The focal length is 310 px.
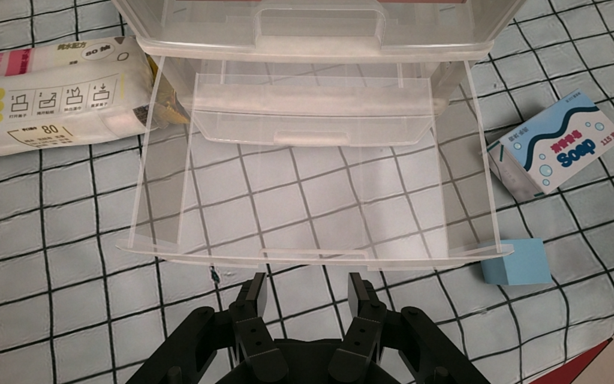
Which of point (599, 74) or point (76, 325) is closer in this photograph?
point (76, 325)

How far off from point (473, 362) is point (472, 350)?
0.010 m

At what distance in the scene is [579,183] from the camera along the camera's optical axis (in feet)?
0.970

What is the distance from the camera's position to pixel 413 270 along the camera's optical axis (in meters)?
0.271

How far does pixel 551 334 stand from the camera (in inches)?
10.54

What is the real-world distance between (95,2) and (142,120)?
0.631 ft

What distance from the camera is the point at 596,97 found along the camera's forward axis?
0.322 metres

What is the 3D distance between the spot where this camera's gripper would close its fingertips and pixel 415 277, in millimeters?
113

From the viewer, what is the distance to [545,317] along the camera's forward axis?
0.262 metres

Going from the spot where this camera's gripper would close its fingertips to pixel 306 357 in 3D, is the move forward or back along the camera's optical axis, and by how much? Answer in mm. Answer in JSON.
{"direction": "back", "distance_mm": 79}

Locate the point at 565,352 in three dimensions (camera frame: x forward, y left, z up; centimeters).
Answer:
(27.5, -23.0, -14.3)

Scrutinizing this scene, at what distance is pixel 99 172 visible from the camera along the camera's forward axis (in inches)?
11.81

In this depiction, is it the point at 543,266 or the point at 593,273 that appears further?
the point at 593,273

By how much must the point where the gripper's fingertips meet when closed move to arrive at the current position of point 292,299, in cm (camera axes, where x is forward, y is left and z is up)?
(6.3, 1.3, -3.0)

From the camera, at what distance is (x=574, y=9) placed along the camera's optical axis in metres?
0.350

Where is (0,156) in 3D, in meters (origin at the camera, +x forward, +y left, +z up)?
(0.304, 0.301, 0.034)

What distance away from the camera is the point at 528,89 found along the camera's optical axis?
326 mm

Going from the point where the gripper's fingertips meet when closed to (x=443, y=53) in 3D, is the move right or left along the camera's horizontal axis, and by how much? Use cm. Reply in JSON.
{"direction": "right", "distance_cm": 8.1}

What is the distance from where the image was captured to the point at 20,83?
10.41 inches

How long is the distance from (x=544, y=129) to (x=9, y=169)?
19.65 inches

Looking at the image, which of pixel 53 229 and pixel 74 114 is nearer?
pixel 74 114

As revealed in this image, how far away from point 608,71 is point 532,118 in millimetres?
151

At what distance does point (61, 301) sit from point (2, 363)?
0.203ft

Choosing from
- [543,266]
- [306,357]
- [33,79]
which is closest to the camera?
[306,357]

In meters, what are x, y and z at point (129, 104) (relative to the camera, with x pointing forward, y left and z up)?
(0.266, 0.153, 0.076)

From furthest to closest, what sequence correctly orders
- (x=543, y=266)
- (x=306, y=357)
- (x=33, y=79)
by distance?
(x=33, y=79) > (x=543, y=266) > (x=306, y=357)

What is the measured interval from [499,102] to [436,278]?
0.196 metres
